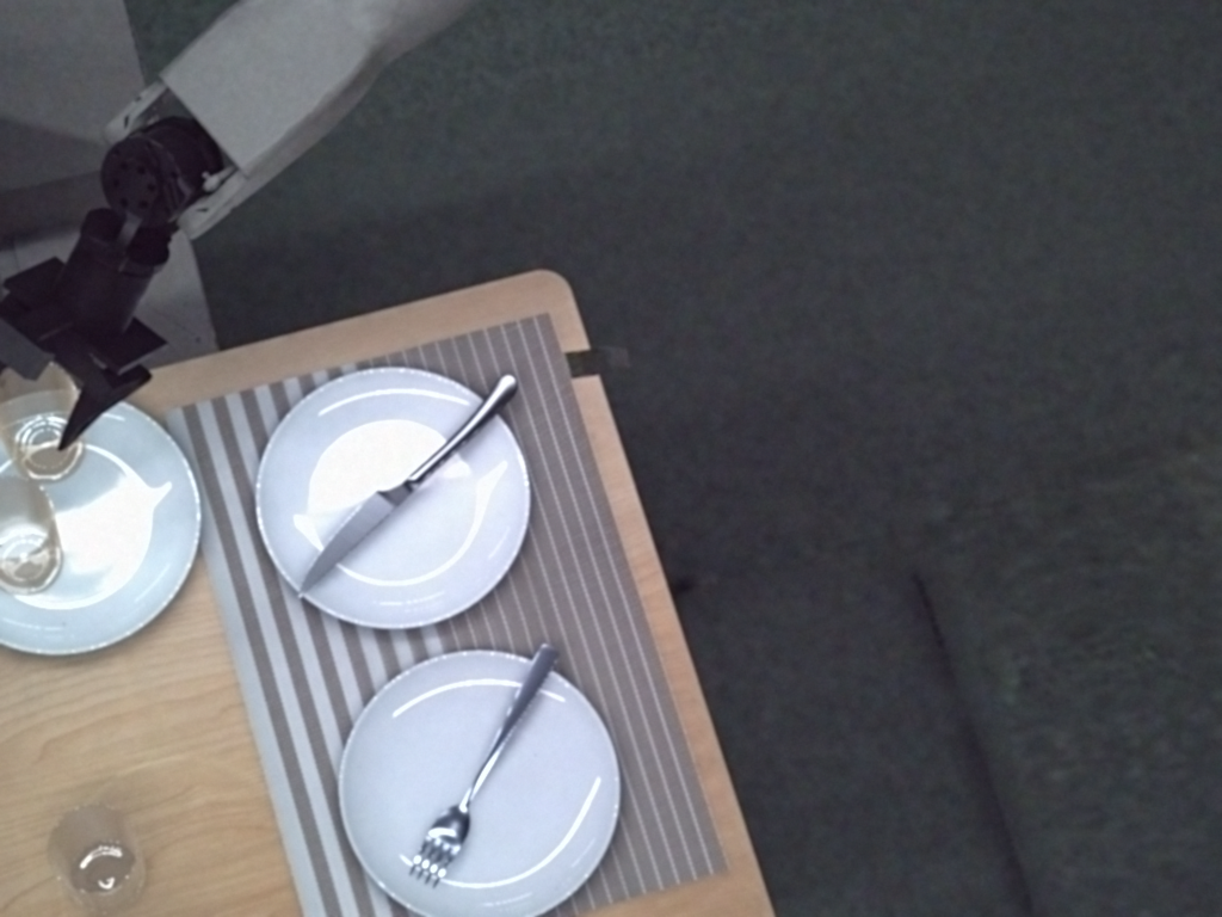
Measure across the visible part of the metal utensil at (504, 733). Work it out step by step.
True size ~ 16.3 cm
Edge pixels: (443, 842), (554, 647)
Apparent size = sqrt((554 - 443)**2 + (842 - 647)**2) = 224 px
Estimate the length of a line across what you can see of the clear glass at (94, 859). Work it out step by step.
True size ~ 6.1 cm
Edge pixels: (51, 868), (141, 851)
Apparent size = sqrt((141 - 51)**2 + (868 - 851)**2) = 92 px
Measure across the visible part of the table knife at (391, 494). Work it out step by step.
True size ~ 21.3 cm
Edge pixels: (306, 573), (516, 379)
Apparent size = sqrt((516 - 306)**2 + (573 - 379)**2) = 286 px
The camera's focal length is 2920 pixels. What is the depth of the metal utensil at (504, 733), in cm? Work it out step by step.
Distance = focal length * true size / apparent size = 2920 * 16.3 / 224 = 212.5 cm
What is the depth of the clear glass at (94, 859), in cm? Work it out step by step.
Distance = focal length * true size / apparent size = 2920 * 6.1 / 92 = 193.6 cm
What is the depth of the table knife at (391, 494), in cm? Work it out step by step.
Distance = focal length * true size / apparent size = 2920 * 21.3 / 286 = 217.5 cm
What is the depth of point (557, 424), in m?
2.202
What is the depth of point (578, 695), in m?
2.120
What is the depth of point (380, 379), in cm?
218.5
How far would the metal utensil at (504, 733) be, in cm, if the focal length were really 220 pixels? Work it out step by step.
Distance = focal length * true size / apparent size = 220 * 16.3 / 224 = 16.0 cm
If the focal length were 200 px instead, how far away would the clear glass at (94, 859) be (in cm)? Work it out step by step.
Distance = focal length * true size / apparent size = 200 * 6.1 / 92 = 13.3 cm
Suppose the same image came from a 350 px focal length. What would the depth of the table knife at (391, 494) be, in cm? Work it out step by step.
Distance = focal length * true size / apparent size = 350 * 21.3 / 286 = 26.1 cm
